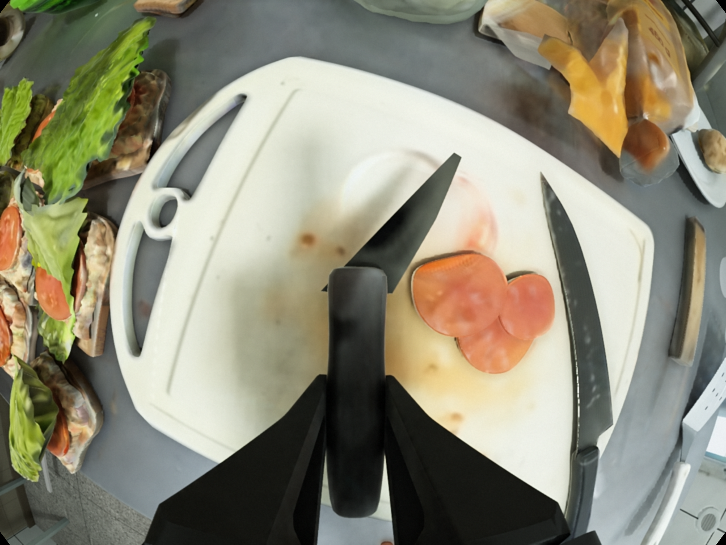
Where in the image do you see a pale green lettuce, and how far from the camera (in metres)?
(50,226), 0.128 metres

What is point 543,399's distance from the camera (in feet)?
0.543

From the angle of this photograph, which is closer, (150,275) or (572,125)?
(150,275)

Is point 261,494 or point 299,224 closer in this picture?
point 261,494

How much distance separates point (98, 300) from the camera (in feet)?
0.519

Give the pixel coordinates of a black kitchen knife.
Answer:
(598, 389)

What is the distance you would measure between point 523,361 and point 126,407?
277mm

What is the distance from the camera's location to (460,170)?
176 millimetres

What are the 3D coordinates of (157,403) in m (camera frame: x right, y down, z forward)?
(-0.132, 0.085, 0.155)

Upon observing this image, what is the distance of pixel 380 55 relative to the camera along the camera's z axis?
0.194m

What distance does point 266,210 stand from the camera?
0.553 feet

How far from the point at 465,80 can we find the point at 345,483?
0.259 meters

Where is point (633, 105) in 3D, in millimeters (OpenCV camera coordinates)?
(219, -135, 152)

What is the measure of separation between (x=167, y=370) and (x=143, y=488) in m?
0.123

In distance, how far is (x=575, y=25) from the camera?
0.182 meters

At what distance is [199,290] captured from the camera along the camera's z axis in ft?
0.534

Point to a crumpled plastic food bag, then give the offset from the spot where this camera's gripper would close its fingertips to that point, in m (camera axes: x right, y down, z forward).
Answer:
(598, 70), offset (0.154, -0.172, 0.021)

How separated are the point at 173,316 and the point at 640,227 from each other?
352mm

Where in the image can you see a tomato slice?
[49, 291]

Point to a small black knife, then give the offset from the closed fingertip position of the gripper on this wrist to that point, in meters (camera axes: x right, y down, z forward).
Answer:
(360,305), offset (0.002, -0.031, -0.009)

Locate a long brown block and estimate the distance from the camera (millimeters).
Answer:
[682,347], 170 millimeters

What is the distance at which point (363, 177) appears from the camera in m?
0.173

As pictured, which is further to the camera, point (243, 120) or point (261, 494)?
point (243, 120)
